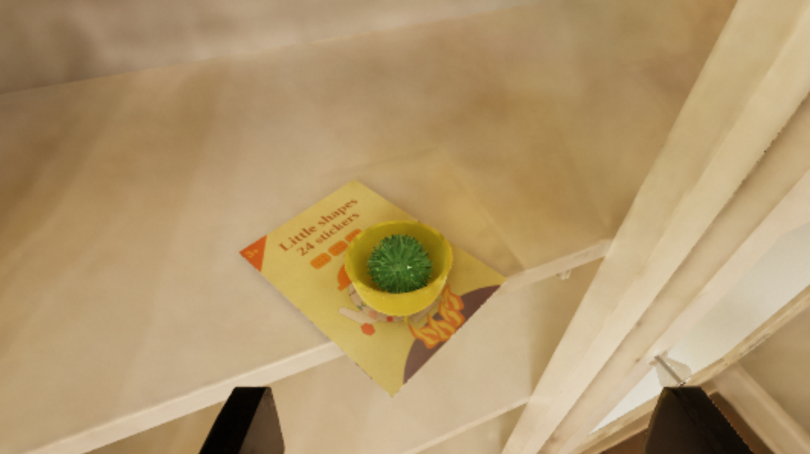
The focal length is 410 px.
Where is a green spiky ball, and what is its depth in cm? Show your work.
Position in the image: (388, 262)
Edge pixels: (373, 277), (427, 251)
Apparent span = √((427 − 373)² + (277 − 251)²) = 60 px
Real span ≈ 3.4 cm
Distance from the camera = focal length × real span ÷ apparent span = 410 × 3.4 ÷ 60 = 23.2 cm
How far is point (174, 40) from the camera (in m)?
0.442
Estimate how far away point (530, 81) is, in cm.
43.7
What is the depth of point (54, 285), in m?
0.265
